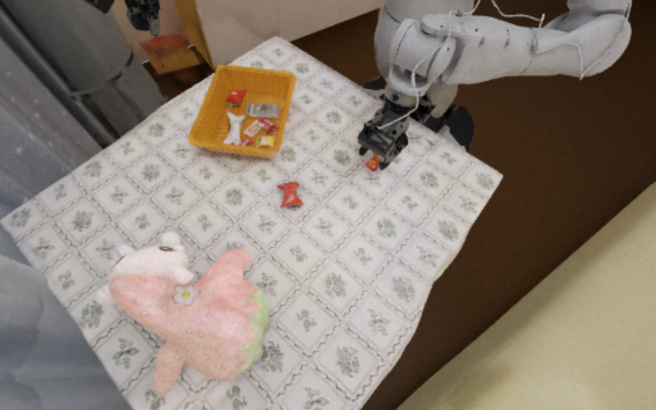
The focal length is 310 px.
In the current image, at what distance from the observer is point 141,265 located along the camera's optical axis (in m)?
0.467

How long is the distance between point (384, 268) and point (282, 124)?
1.325ft

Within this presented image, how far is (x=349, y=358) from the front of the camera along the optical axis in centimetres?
54.0

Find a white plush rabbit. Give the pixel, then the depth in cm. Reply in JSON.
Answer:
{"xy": [141, 263], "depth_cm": 46.9}

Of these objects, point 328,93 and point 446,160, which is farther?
point 328,93

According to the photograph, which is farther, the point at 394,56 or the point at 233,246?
the point at 233,246

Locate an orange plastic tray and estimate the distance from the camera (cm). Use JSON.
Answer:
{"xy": [239, 78], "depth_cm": 83.3}

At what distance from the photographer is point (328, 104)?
0.861m

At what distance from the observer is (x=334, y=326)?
56.6 centimetres

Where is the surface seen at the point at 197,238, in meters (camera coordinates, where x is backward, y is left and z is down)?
(-0.642, 0.277, 0.070)

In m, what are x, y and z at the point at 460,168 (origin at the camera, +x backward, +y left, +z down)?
(-0.769, -0.326, -0.090)

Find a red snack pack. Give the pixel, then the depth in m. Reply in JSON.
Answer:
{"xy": [286, 189], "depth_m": 0.679}

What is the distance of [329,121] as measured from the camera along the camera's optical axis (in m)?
0.833

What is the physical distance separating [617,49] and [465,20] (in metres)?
0.283

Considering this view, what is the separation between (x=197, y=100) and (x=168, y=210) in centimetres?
35.1

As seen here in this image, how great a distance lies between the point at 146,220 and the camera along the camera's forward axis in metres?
0.654

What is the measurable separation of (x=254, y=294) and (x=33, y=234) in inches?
20.55

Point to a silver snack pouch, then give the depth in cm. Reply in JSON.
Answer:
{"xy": [235, 139], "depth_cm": 76.8}

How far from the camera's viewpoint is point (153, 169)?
721mm

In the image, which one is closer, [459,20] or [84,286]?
[459,20]

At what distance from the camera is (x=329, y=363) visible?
1.752ft

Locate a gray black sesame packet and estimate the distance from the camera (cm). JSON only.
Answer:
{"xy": [272, 110], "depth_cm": 81.2}
